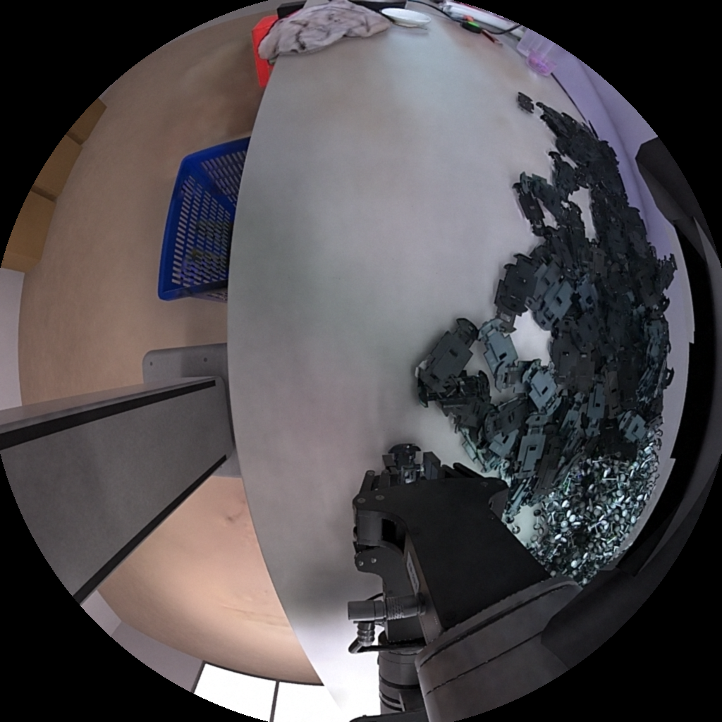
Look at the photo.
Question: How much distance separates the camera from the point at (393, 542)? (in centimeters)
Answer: 10.5

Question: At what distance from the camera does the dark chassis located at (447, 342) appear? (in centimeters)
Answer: 19.5

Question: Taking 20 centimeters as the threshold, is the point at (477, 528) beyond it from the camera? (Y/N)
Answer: N

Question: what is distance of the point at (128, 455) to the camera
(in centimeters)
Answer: 24.6

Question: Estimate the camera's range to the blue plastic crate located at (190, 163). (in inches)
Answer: 19.7

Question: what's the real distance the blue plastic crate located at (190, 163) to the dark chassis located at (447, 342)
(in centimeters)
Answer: 89.6

